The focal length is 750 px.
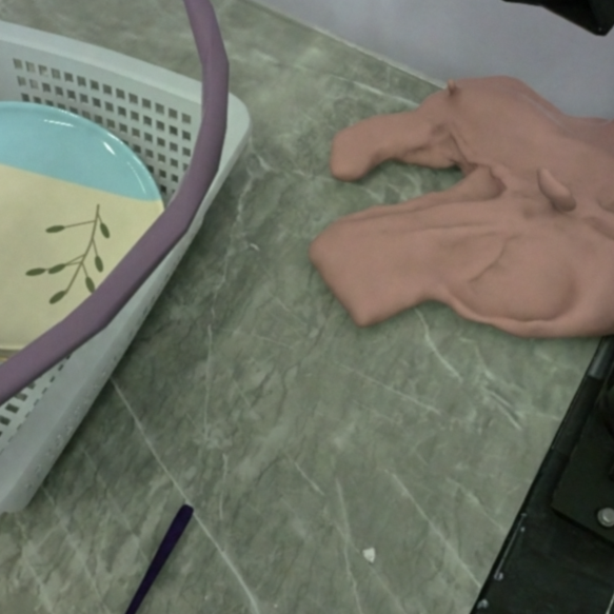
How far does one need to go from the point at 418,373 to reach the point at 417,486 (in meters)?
0.088

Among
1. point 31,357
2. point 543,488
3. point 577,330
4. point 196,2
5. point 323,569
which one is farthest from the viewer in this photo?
point 577,330

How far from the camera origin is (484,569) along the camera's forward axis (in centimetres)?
49.9

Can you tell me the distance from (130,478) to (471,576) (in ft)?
0.786

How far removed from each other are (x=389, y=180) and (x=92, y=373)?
0.346 meters

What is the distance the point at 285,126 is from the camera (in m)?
0.703

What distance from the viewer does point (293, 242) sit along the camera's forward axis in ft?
2.076

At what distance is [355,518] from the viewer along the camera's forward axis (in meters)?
0.513

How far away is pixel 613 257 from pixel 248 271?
0.942 ft

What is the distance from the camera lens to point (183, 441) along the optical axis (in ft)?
1.760

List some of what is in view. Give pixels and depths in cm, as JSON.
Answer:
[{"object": "purple spoon", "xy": [149, 577], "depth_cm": 48.0}]

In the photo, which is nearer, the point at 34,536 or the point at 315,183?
the point at 34,536

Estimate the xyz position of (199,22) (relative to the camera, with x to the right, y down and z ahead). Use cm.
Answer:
(-2.6, -6.8, 18.0)

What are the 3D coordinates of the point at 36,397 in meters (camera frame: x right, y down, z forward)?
(-0.196, 0.065, 0.545)

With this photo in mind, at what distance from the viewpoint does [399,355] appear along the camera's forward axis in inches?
22.87

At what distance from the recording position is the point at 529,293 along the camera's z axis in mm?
594

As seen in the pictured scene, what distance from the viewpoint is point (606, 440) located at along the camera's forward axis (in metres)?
0.532

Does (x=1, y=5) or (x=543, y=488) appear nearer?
(x=543, y=488)
